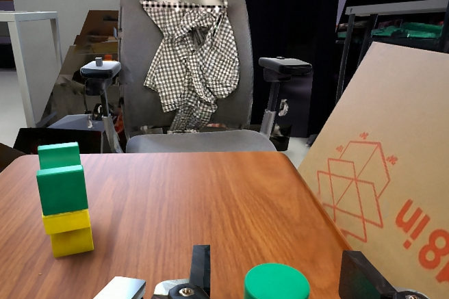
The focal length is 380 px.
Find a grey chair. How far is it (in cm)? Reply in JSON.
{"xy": [178, 62], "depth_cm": 133.3}
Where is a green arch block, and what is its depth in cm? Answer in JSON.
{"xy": [65, 172], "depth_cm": 24.6}
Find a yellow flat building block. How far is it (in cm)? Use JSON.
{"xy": [76, 223], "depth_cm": 26.2}
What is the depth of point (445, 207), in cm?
28.8
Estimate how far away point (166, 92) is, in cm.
135.1
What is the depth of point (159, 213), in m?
0.347
